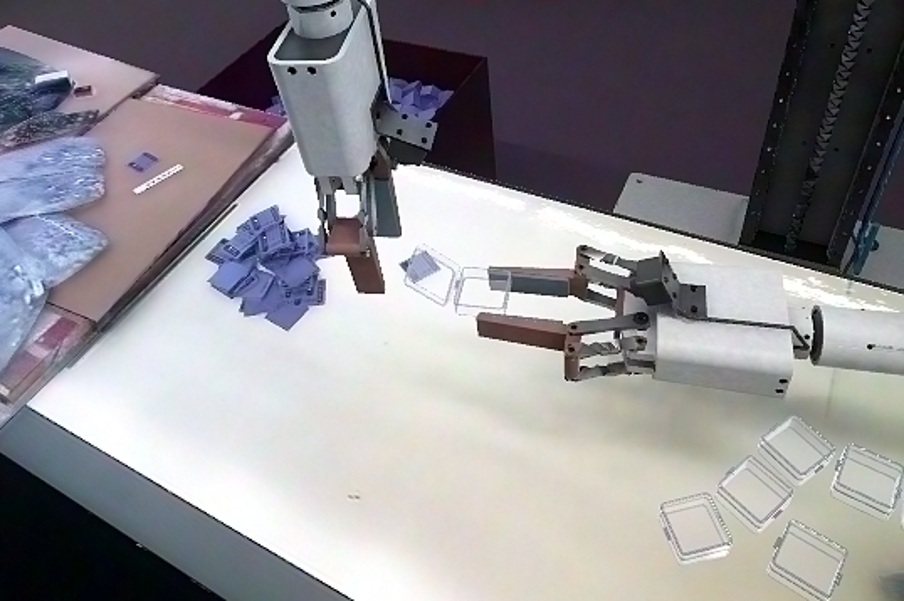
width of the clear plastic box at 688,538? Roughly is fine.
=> 4 cm
